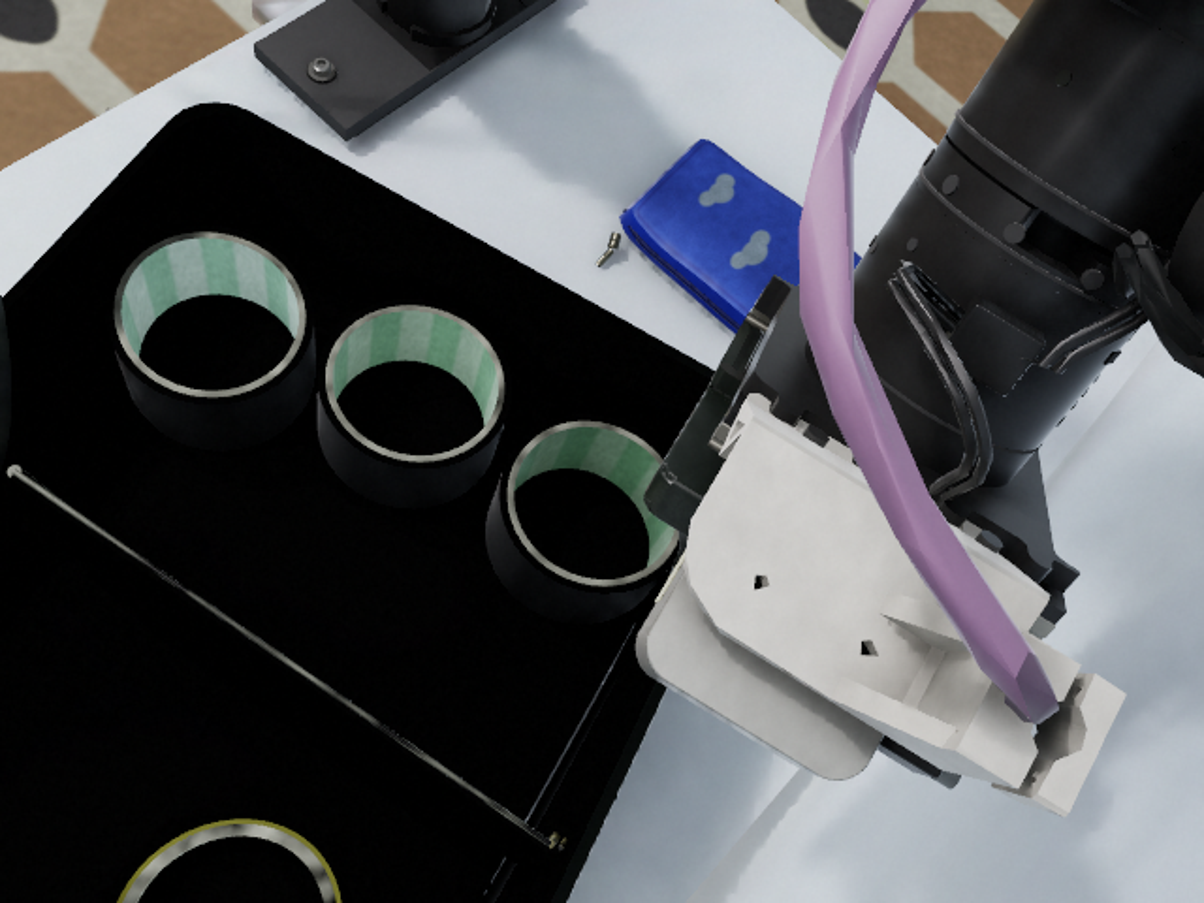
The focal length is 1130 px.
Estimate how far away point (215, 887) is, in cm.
45.3
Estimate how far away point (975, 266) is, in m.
0.223
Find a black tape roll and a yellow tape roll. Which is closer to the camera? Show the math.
Black tape roll: at (377, 478), depth: about 50.7 cm
Yellow tape roll: at (307, 856), depth: about 44.8 cm
Compare the depths: 44.8 < 50.7
Answer: yellow tape roll
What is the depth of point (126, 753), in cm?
46.6
